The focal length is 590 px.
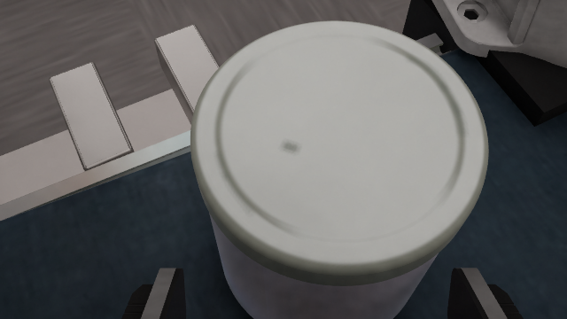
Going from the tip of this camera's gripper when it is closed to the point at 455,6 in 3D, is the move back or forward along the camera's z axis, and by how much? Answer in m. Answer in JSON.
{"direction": "forward", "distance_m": 0.133}

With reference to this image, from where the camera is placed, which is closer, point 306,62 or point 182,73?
point 306,62

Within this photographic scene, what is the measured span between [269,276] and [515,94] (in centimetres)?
19.1

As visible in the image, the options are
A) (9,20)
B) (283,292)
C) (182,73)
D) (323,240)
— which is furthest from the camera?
(9,20)

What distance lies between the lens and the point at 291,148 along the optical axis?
0.602ft

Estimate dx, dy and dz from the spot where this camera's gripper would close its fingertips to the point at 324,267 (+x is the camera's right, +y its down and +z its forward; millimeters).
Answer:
(1, -11, -30)

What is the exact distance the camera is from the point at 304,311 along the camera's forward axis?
0.684ft

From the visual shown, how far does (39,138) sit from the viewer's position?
1176 millimetres

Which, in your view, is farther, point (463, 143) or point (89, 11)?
point (89, 11)

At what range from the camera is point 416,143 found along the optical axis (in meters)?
0.185

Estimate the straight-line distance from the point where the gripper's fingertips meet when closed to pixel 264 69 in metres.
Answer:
0.073

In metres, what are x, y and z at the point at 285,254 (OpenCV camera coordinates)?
(0.001, 0.027, 0.167)

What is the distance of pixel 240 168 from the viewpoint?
180mm

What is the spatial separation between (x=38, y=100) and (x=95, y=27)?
22.0cm

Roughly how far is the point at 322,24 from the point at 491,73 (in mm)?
152

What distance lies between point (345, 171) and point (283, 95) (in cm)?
3.4

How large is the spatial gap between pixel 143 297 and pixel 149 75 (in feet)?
3.704

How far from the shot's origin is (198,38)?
0.384 metres

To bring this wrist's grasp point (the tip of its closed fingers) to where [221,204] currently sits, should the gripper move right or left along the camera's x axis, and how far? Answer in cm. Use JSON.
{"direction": "left", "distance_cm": 2.9}

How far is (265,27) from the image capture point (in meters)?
1.323

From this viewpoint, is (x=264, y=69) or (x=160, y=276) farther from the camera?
(x=264, y=69)

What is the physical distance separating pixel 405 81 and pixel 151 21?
121.8 centimetres

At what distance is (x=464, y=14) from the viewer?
330 millimetres

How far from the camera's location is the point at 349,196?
0.175 m

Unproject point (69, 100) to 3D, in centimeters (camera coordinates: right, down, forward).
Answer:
(-13.0, -3.6, 35.9)

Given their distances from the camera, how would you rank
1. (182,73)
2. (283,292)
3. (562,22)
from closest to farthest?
(283,292), (562,22), (182,73)

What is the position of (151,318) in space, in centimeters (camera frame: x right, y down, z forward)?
(-3.5, 4.3, 15.8)
